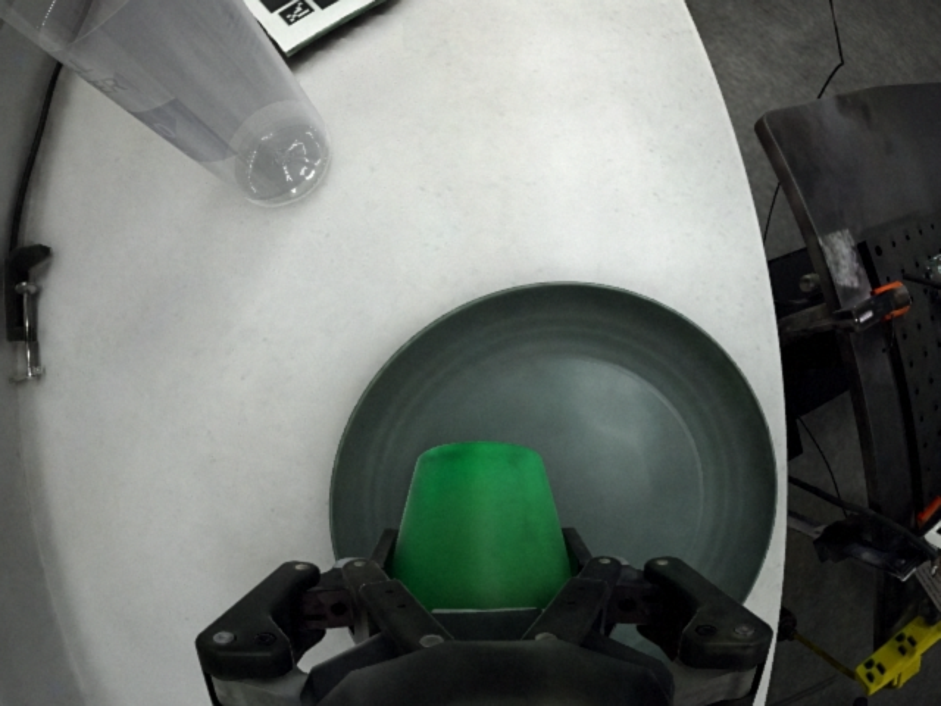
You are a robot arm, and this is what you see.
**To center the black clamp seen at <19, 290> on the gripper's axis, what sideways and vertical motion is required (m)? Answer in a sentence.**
The sideways and vertical offset from the gripper's axis to the black clamp seen at <19, 290> is 0.394 m to the left and 0.139 m up.

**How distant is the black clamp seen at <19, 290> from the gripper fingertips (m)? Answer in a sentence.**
The straight-line distance between the gripper tips and the black clamp seen at <19, 290> is 0.425 m.

